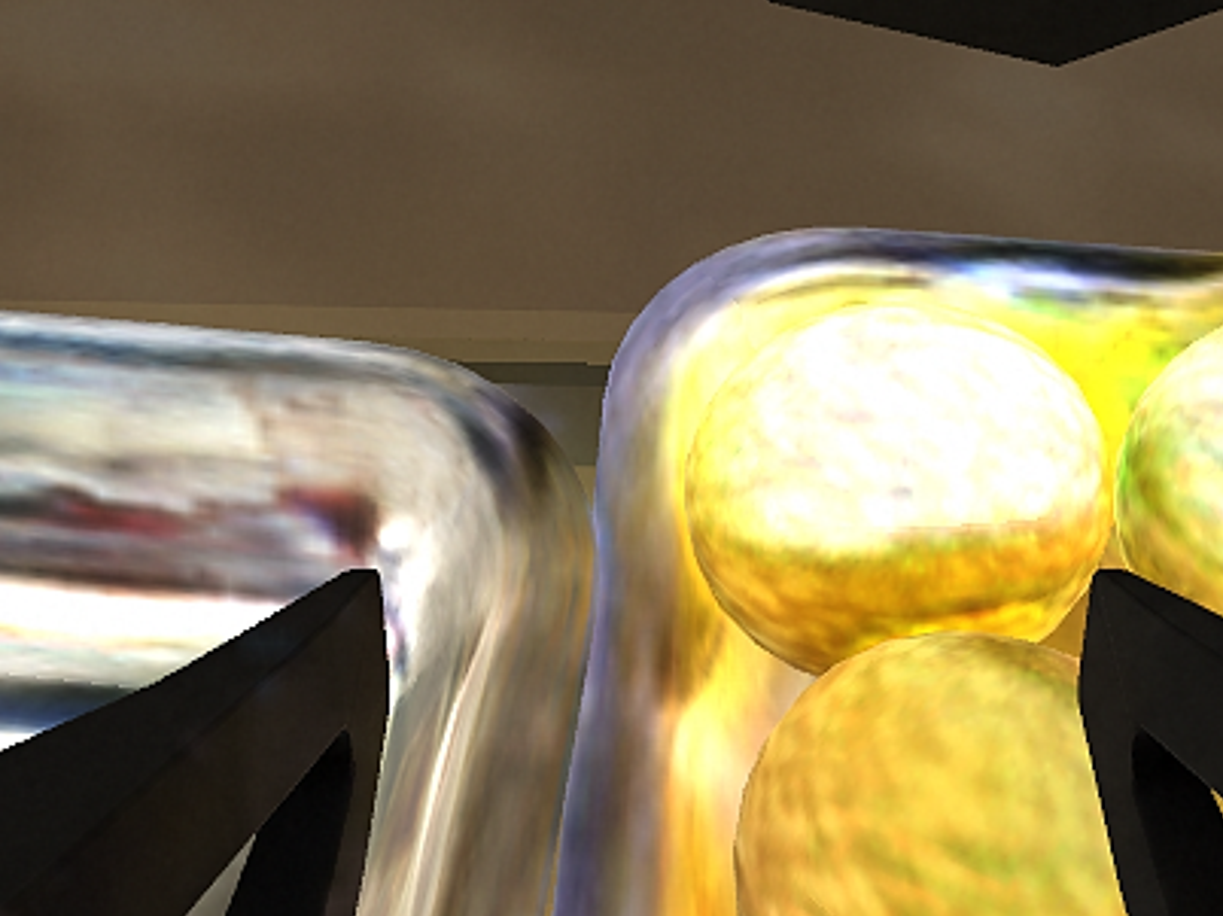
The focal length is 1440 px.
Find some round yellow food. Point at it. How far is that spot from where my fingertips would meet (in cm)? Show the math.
Where the fingertips would meet: at (735, 630), depth ≈ 12.8 cm
Round yellow food: at (993, 458), depth ≈ 17.5 cm
Ahead = object depth - fingertip depth = 17.5 - 12.8 = 4.7 cm
Right of the fingertips ≈ 3.3 cm
Down from the fingertips ≈ -0.9 cm
Distance = √(ahead² + right² + down²) = √(4.7² + 3.3² + (-0.9)²) = 5.8 cm
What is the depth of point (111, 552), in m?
0.210
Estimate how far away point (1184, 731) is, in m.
0.104
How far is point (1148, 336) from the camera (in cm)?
21.9
